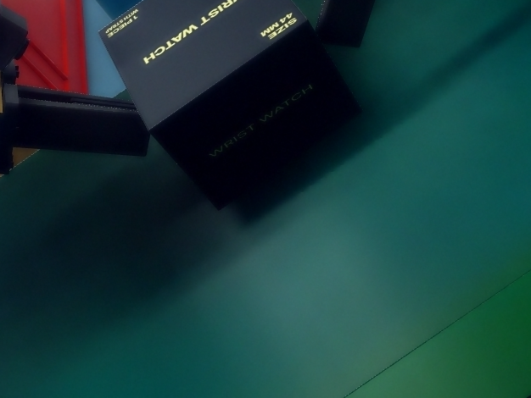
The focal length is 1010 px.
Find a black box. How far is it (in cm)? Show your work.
Location: (238, 77)
Edge pixels: (147, 129), (306, 17)
Size in the image = √((306 − 147)² + (129 − 17)²) = 194 px
True size ≈ 9.2 cm
Depth = focal length × true size / size in the image = 1010 × 9.2 / 194 = 47.9 cm
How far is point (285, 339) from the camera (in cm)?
48.9
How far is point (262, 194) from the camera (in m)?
0.550
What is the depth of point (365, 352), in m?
0.465
